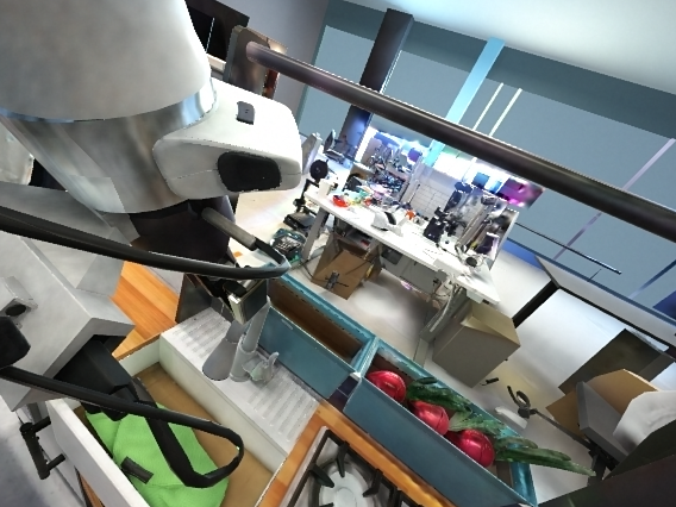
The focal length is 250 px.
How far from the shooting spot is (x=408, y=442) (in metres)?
0.388

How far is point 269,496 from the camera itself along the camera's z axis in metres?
0.339

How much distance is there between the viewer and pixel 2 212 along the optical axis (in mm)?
45

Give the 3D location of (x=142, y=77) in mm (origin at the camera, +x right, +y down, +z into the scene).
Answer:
(-72, -64, 88)

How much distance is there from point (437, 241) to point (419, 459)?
1.458 m

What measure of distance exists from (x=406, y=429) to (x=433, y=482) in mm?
108

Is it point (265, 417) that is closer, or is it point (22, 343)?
point (22, 343)

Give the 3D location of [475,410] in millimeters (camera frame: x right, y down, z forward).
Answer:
(223, 259, 419)

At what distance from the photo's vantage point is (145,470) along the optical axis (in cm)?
34.7

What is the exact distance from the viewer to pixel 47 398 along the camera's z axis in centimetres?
8.4

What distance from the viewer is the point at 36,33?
0.230 feet

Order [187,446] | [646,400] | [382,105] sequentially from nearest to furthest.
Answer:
[382,105] → [187,446] → [646,400]

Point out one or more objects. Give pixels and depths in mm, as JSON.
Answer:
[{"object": "toy radish", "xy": [477, 443], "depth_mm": 365}, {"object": "faucet", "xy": [216, 370], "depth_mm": 310}]

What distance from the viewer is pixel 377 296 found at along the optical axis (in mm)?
2015

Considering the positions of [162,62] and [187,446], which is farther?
[187,446]

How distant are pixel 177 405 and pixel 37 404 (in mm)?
267

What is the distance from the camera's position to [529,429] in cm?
147.9

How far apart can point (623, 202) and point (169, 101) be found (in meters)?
0.334
